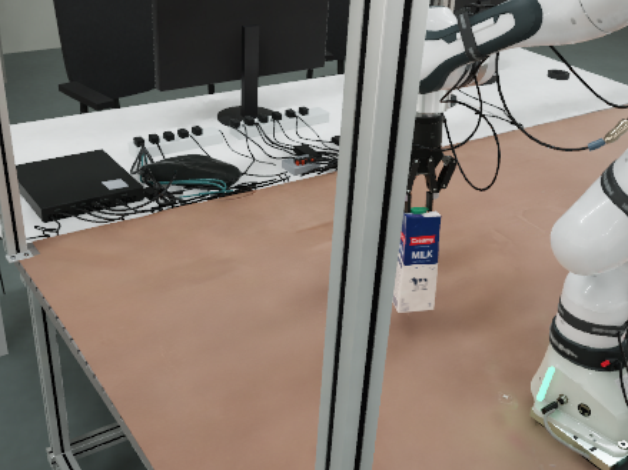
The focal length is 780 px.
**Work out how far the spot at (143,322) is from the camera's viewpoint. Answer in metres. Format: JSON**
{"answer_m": 1.50}

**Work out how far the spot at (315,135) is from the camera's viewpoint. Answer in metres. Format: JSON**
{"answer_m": 2.41}

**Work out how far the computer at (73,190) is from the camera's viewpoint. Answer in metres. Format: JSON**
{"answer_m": 1.90}

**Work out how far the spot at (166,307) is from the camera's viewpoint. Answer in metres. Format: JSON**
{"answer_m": 1.55}

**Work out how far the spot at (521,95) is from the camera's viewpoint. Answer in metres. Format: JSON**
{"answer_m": 2.87}

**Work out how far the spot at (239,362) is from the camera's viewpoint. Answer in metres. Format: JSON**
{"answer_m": 1.41}

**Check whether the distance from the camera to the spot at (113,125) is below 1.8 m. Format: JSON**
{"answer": false}

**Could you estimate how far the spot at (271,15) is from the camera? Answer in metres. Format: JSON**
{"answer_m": 2.39}

